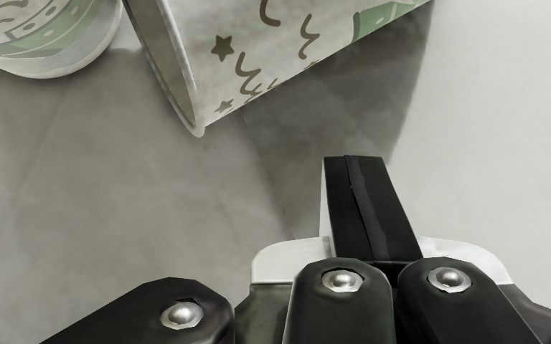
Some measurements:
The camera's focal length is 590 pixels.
| the spot at (437, 21) camera depth (millimeters) | 224 |
| distance from camera to the spot at (202, 289) (millimeters) | 67 |
| 3D distance between the spot at (99, 299) and the spot at (202, 289) (millimeters) | 160 |
| the spot at (463, 206) distance from lens (millimeters) | 216 |
| the spot at (316, 198) camera depth (millimeters) | 216 |
